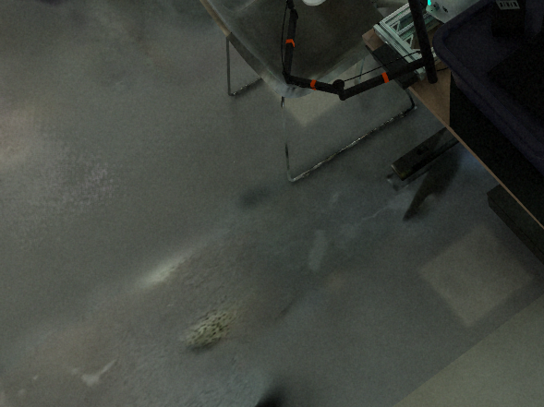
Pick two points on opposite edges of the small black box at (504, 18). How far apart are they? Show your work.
Physical size ≈ 10.3 cm
Endpoints: (491, 18), (526, 18)
Apparent size = 526 − 491 = 35 px
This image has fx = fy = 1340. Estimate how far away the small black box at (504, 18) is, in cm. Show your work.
Depth = focal length × physical size ÷ apparent size = 1340 × 10.3 ÷ 35 = 394.3 cm
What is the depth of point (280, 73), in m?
4.720
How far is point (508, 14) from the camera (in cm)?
396.1
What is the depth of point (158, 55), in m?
5.463
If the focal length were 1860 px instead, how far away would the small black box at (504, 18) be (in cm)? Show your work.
Depth = focal length × physical size ÷ apparent size = 1860 × 10.3 ÷ 35 = 547.4 cm
